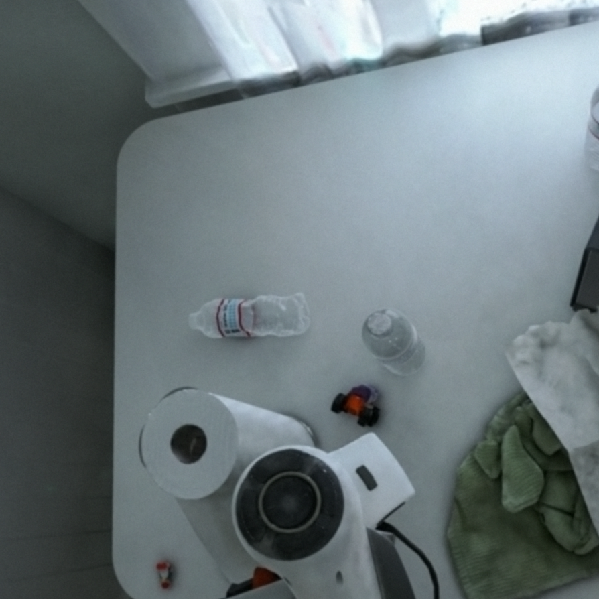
Please give distance of the toy truck @ (x=346, y=404) from the standing water bottle @ (x=410, y=352).
A) 25.3 centimetres B) 12.8 centimetres C) 18.0 centimetres D) 9.1 centimetres
B)
Please give distance of point (x=323, y=500) from point (x=226, y=550).
A) 21.9 centimetres B) 47.8 centimetres C) 10.1 centimetres D) 4.6 centimetres
B)
Please give distance of point (x=319, y=537) from point (x=239, y=161).
A) 52.5 centimetres B) 84.1 centimetres
B)
Please give distance of point (x=256, y=164) from point (x=58, y=545).
A) 18.0 centimetres B) 104.9 centimetres C) 32.4 centimetres D) 58.3 centimetres
B)
Estimate depth: the standing water bottle @ (x=410, y=352).
A) 89.4 centimetres B) 23.0 centimetres C) 45.4 centimetres
A)
Which is the closer of the two, point (x=239, y=161) or point (x=519, y=206)?
A) point (x=239, y=161) B) point (x=519, y=206)
B)
Say whether point (x=323, y=500) sits closer to the lens than the toy truck @ (x=346, y=404) does.
A) No B) Yes
B)
Which has the larger depth value, point (x=226, y=550) or point (x=58, y=545)?
A) point (x=226, y=550) B) point (x=58, y=545)
B)
